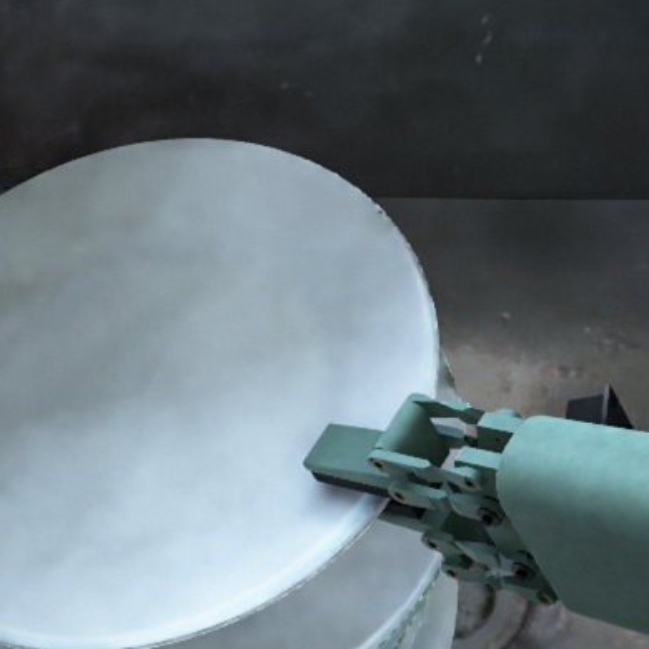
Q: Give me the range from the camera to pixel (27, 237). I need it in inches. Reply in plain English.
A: It's 37.0 inches away.
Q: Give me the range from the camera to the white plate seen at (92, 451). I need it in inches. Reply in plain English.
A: It's 34.2 inches away.
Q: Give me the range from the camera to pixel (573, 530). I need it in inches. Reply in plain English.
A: It's 27.9 inches away.
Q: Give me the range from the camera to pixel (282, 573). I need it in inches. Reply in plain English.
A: It's 31.3 inches away.
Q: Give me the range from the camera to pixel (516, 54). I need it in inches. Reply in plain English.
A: It's 42.8 inches away.
